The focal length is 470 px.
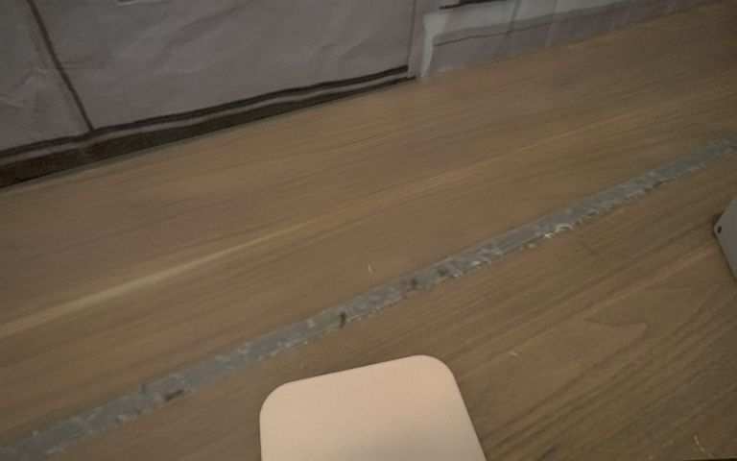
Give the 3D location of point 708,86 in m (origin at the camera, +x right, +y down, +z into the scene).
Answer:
(0.390, -0.164, 0.535)

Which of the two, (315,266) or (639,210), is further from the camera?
(639,210)

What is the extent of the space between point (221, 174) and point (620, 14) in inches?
23.03

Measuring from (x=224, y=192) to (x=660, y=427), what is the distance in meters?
0.364

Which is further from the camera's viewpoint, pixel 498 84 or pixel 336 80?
pixel 498 84

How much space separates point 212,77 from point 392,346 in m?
0.315

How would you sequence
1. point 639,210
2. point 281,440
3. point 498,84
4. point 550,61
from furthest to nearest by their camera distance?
point 550,61 > point 498,84 > point 639,210 > point 281,440

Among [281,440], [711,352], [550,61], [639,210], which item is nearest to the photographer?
[281,440]

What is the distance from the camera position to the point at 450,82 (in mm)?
559

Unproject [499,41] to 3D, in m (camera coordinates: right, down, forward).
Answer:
(0.164, -0.236, 0.584)

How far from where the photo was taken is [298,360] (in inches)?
11.69

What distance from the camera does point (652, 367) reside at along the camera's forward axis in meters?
0.287

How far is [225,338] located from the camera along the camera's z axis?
1.018 ft

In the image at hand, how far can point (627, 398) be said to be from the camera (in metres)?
0.274

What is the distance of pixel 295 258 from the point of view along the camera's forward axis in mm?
360

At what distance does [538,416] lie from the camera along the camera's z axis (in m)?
0.267

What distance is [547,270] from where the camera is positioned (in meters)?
0.345

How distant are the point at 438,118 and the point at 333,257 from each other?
0.224 metres

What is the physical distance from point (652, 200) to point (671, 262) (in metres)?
0.073

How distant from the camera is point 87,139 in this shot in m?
0.441

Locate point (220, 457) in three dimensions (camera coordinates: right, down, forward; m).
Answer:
(-0.081, 0.124, 0.256)

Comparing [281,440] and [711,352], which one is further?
[711,352]

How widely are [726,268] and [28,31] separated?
1.818 feet
